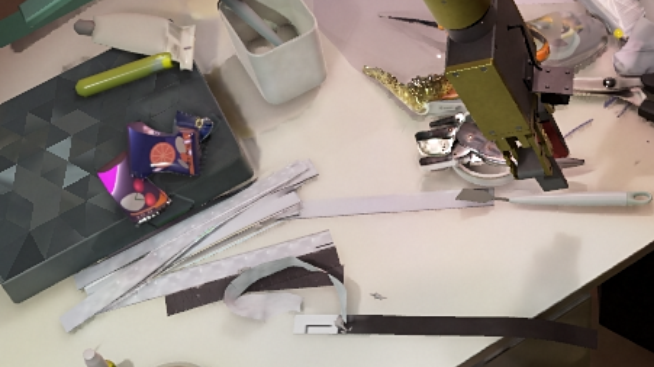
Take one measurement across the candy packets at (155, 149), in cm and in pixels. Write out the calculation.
Real size ≈ 6.9 cm
Edges: (127, 151), (199, 147)
Apparent size = sqrt((199 - 127)^2 + (151 - 147)^2) = 72 px
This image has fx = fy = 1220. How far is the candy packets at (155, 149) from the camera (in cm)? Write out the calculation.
Depth = focal length * real size / apparent size = 1220 * 6.9 / 72 = 116.9 cm
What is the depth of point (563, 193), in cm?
117.6
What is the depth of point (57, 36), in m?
1.324
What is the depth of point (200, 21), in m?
1.321
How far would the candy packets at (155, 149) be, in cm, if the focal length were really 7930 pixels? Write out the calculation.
Depth = focal length * real size / apparent size = 7930 * 6.9 / 72 = 760.0 cm
